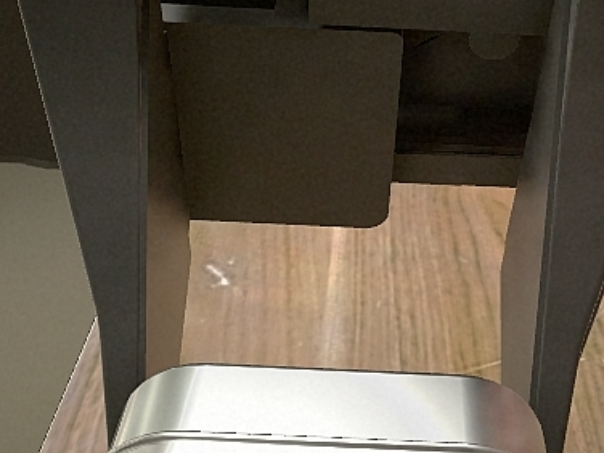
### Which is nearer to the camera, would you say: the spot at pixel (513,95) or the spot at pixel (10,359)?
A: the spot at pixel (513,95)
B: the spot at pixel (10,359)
A

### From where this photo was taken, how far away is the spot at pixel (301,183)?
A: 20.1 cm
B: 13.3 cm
A

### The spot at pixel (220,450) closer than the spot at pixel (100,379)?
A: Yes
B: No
A

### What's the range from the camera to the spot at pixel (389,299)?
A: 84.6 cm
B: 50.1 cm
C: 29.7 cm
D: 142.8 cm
B

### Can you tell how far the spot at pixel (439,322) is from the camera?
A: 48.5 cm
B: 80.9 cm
A

